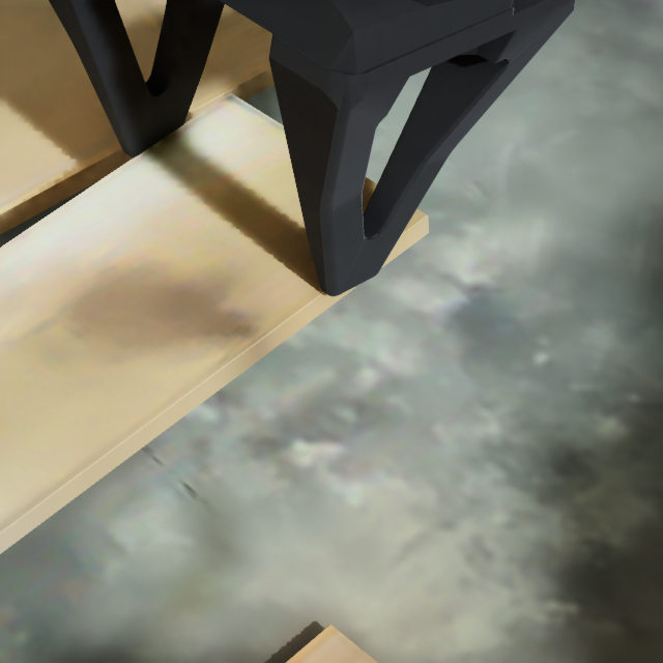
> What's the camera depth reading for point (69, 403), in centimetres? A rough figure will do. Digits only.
45
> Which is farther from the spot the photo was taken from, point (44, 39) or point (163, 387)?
point (44, 39)
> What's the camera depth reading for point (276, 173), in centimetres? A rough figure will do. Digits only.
49
